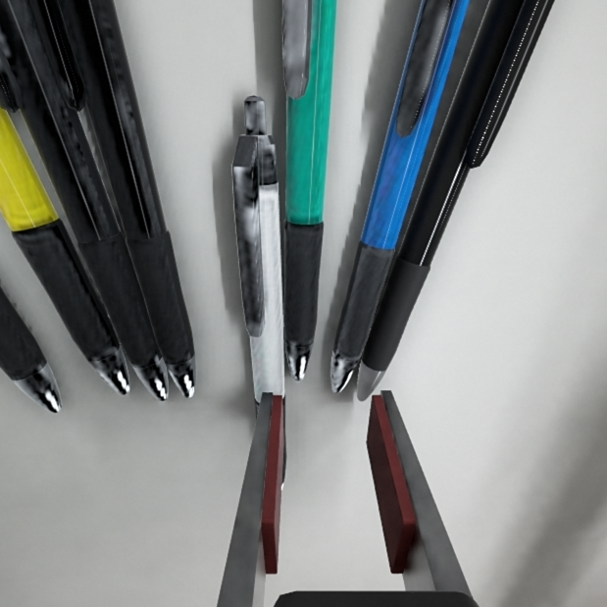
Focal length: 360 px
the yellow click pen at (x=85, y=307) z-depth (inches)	4
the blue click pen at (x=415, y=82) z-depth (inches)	3
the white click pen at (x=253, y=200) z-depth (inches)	3
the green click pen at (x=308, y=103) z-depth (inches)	3
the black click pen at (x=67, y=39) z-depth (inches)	3
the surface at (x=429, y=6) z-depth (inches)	3
